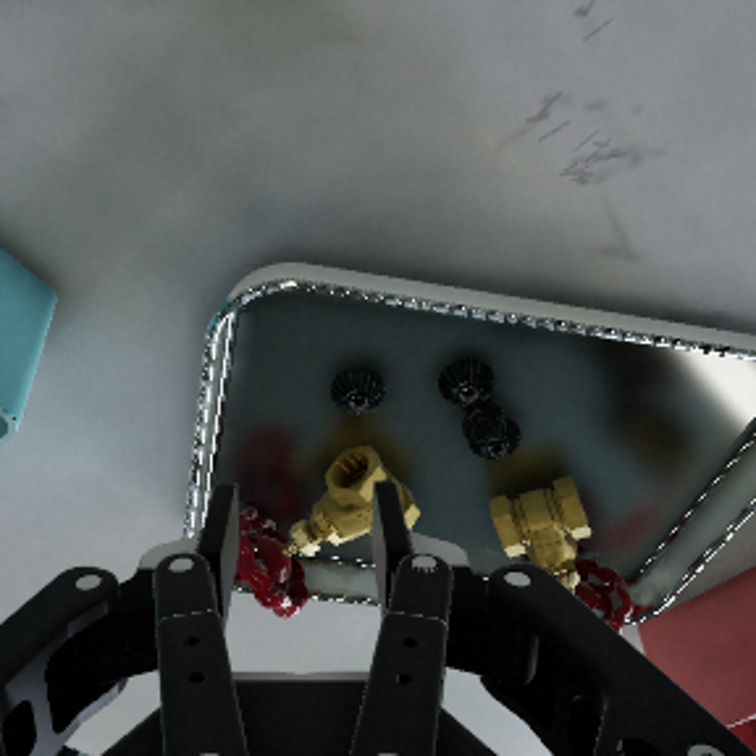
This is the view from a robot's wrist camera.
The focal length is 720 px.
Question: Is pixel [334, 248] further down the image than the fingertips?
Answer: Nope

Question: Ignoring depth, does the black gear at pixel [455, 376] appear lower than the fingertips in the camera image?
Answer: Nope

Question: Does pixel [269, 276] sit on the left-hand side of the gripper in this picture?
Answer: Yep

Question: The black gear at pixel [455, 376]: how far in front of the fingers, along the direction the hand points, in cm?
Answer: 7.3 centimeters

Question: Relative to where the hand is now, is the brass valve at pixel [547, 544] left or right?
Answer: Right

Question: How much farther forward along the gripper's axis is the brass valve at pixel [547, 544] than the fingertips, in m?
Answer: 0.084 meters

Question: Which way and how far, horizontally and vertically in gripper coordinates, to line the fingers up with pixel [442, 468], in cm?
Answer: 5.8 centimeters to the right and 3.7 centimeters down

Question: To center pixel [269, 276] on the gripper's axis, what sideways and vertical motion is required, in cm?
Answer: 1.2 centimeters to the left and 5.5 centimeters up

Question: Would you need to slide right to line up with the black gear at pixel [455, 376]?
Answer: Yep

